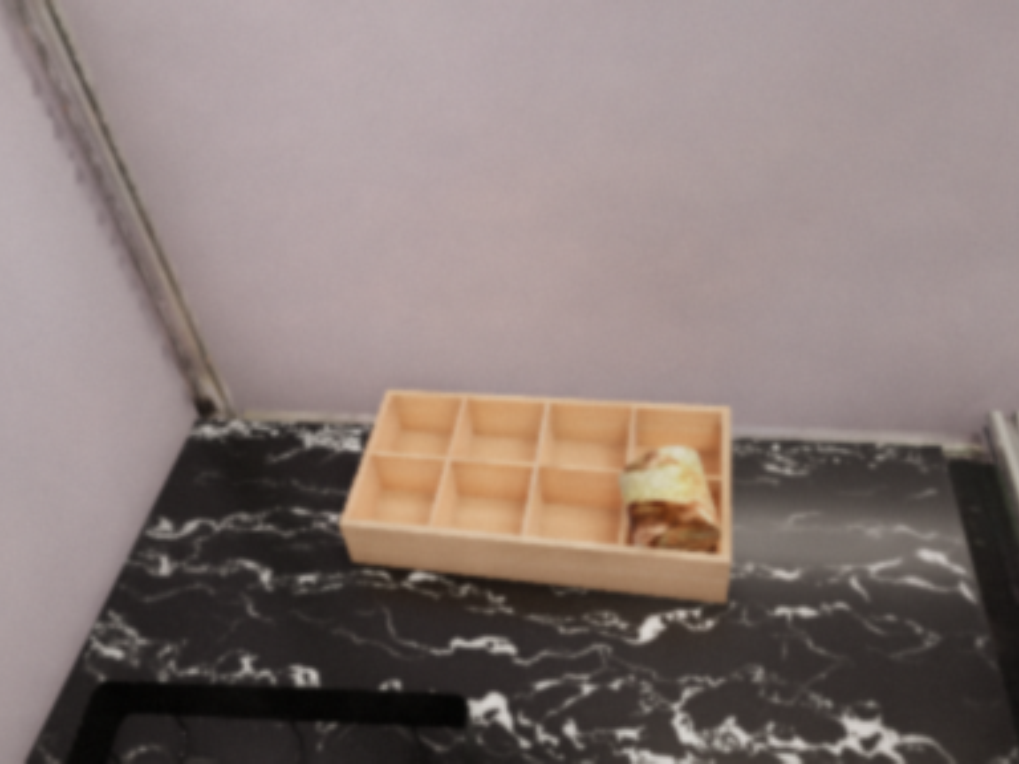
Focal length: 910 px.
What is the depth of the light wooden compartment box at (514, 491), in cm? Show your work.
Real size ≈ 31.4 cm
Opposite edges: (353, 483), (729, 504)
Size in pixels = √((729 − 353)² + (504 − 483)²) = 377 px
Depth = focal length × real size / size in pixels = 910 × 31.4 / 377 = 75.8 cm
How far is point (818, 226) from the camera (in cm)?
72.4
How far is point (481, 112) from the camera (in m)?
0.715
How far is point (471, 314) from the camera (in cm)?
86.4
